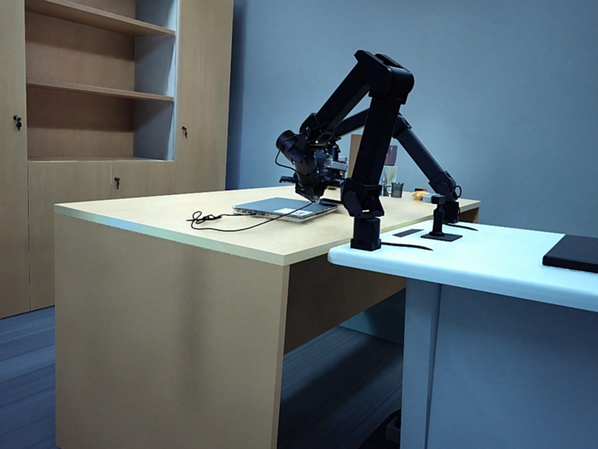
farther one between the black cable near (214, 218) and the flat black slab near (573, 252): the black cable
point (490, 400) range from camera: 1.25 metres
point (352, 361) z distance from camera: 2.38 metres
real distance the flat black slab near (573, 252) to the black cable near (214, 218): 0.86 metres
